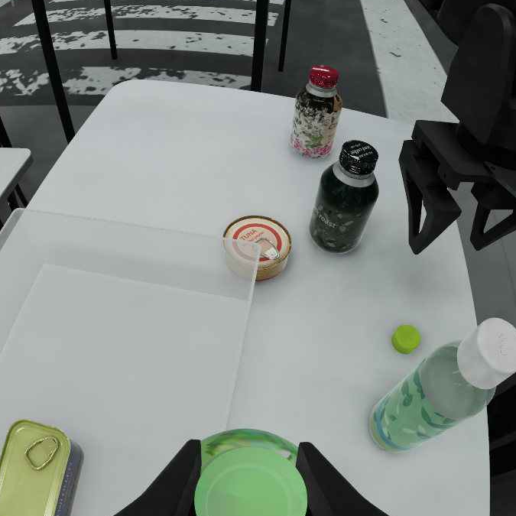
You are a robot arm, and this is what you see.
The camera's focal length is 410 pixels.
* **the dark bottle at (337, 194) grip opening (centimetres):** 6.3
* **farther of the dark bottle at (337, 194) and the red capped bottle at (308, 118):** red capped bottle
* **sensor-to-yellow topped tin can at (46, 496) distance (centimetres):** 26.7
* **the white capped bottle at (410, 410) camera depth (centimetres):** 27.2
